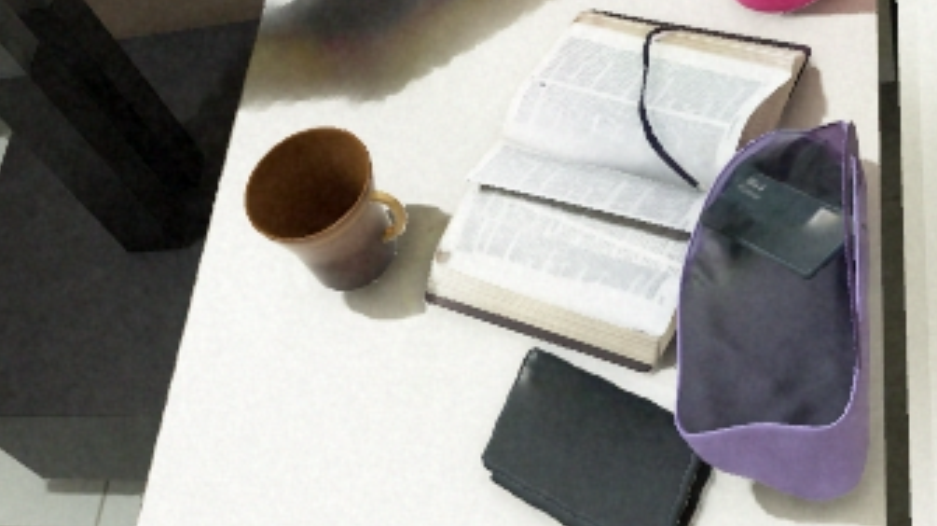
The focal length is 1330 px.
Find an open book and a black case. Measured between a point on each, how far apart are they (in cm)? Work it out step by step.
Open book: pixel (518, 258), depth ~ 85.2 cm
Black case: pixel (558, 429), depth ~ 79.1 cm
Gap in the image plane ~ 10.7 cm
Depth gap = 85.2 - 79.1 = 6.1 cm
Total distance = sqrt(gap in the image plane**2 + depth gap**2) = sqrt(10.7**2 + 6.1**2) = 12.3 cm
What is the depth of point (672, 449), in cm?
75.7
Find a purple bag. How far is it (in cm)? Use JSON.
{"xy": [804, 362], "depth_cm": 69.9}
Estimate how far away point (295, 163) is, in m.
0.90
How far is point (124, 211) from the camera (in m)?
1.63
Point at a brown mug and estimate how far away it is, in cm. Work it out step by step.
Position in the image: (339, 205)
Edge pixels: (271, 148), (388, 265)
Apparent span = sqrt((388 - 271)**2 + (265 - 148)**2) = 165 px
Actual span ~ 11.2 cm
Distance from the camera = focal length * actual span / apparent span = 1330 * 11.2 / 165 = 90.3 cm
